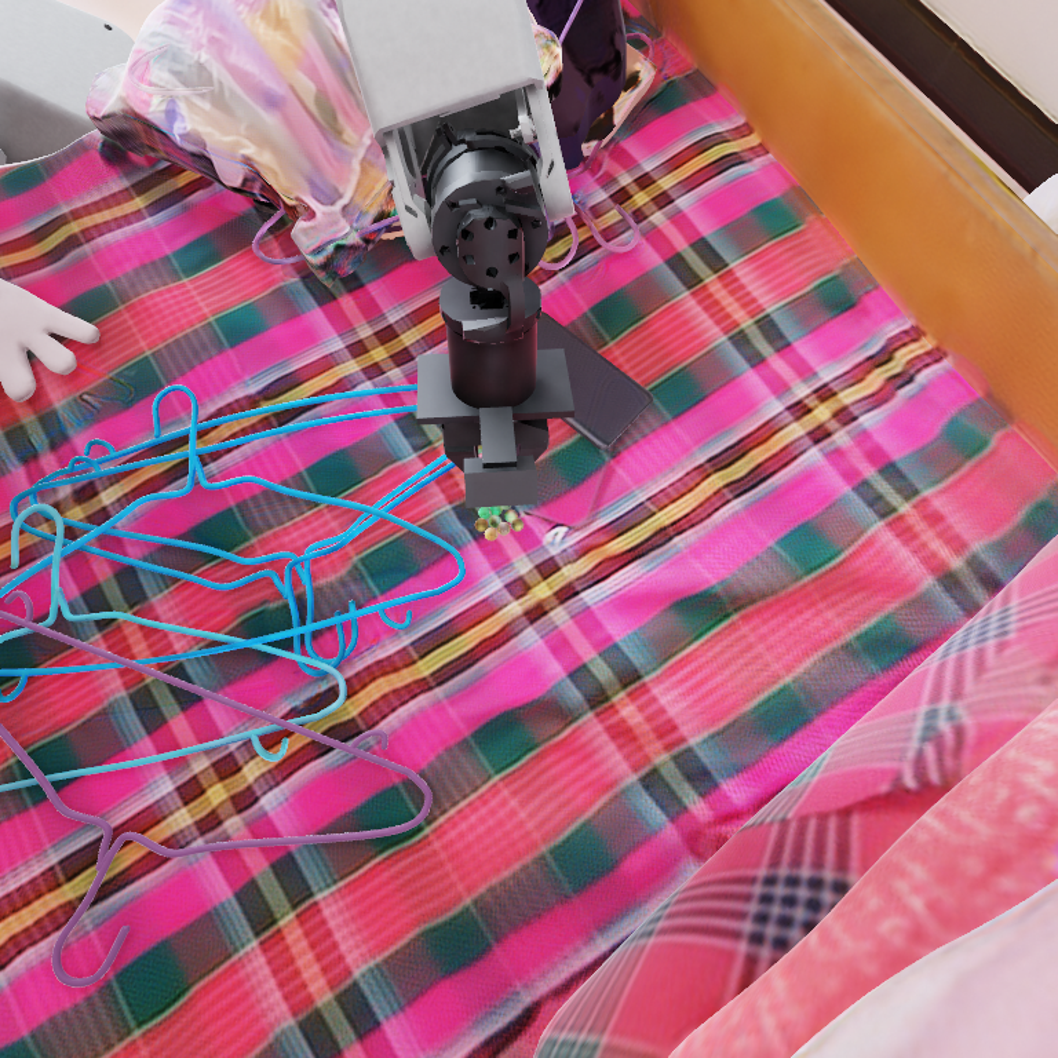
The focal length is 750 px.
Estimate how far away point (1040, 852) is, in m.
0.330
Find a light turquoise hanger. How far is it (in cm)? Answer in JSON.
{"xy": [61, 601], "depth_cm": 61.3}
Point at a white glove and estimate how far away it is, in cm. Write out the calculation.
Location: (28, 316)
Endpoints: (5, 393), (51, 305)
Size in pixels = sqrt((51 - 5)^2 + (393 - 305)^2) = 99 px
True size ≈ 9.7 cm
Distance = focal length * true size / size in pixels = 750 * 9.7 / 99 = 73.5 cm
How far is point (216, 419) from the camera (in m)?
0.682
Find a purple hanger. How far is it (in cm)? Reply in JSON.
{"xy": [25, 758], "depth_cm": 57.6}
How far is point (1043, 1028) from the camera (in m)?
0.197
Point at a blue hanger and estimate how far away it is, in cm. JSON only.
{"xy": [190, 482], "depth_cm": 64.7}
